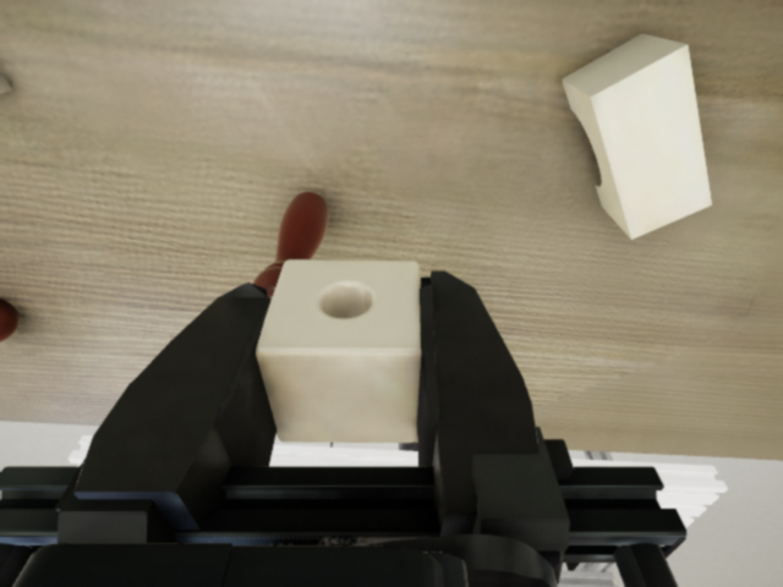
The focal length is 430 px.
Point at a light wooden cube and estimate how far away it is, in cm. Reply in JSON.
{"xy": [313, 340], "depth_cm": 7.6}
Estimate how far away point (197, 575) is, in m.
0.02
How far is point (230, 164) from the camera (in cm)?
18.0
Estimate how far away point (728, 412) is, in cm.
27.7
